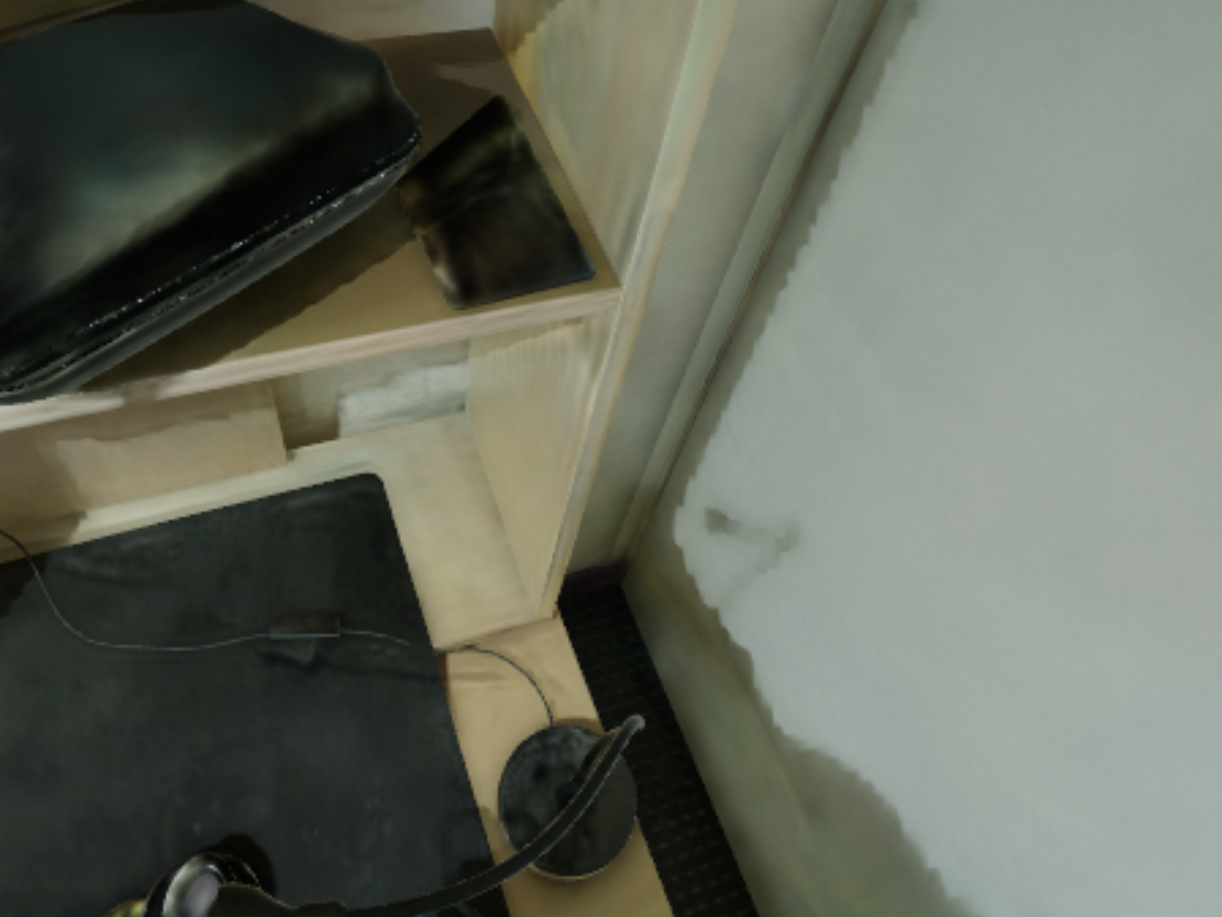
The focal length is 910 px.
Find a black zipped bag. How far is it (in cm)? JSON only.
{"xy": [36, 213], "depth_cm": 34.2}
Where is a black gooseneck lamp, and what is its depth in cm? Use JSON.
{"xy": [556, 834], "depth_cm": 38.8}
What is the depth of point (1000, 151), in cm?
68.8
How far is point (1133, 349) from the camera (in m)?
0.617
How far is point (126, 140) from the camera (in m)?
0.361
